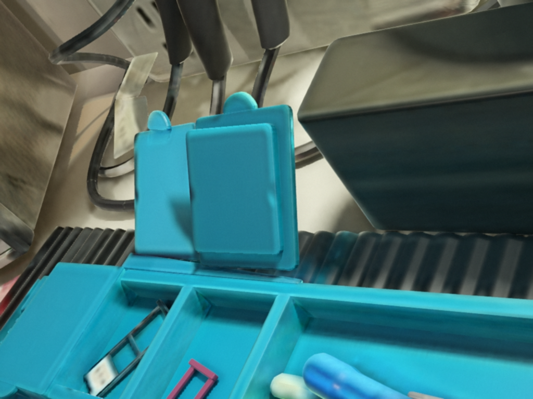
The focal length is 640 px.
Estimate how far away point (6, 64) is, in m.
0.38
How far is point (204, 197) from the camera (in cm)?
20.8
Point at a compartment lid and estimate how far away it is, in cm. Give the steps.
Location: (251, 187)
Edges: (238, 92), (245, 268)
Apparent span = √((245 - 238)² + (268 - 92)²) = 176 px
Physical span ≈ 5.6 cm
Depth = focal length × physical span / apparent span = 640 × 5.6 / 176 = 20.4 cm
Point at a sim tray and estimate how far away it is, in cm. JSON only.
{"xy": [99, 382], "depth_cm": 21.9}
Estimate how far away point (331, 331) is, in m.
0.18
